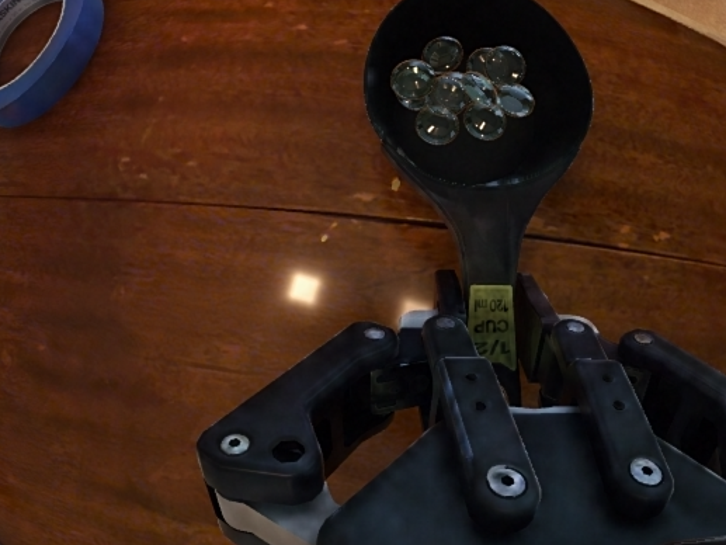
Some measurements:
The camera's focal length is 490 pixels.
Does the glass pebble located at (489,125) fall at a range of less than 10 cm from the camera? No
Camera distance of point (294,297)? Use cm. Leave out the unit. 21.2
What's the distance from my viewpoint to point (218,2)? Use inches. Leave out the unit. 9.2
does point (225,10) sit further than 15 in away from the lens No
